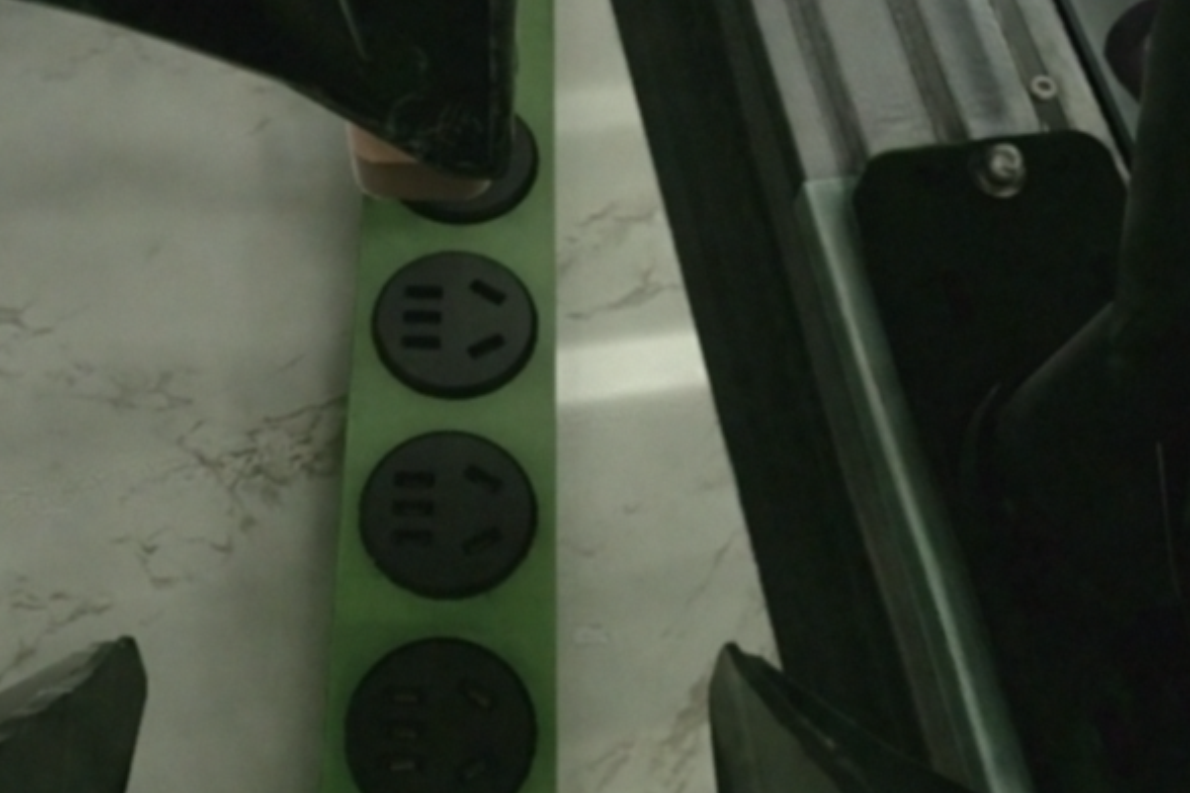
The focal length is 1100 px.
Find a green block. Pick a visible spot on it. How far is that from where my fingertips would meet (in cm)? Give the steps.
Where the fingertips would meet: pixel (421, 642), depth ≈ 14.3 cm
Green block: pixel (426, 391), depth ≈ 23.8 cm
Ahead = object depth - fingertip depth = 23.8 - 14.3 = 9.5 cm
Right of the fingertips ≈ -0.5 cm
Down from the fingertips ≈ -4.1 cm
Total distance = √(ahead² + right² + down²) = √(9.5² + (-0.5)² + (-4.1)²) = 10.4 cm
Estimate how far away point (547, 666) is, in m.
0.218
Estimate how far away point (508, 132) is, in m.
0.189
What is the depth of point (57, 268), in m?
0.281
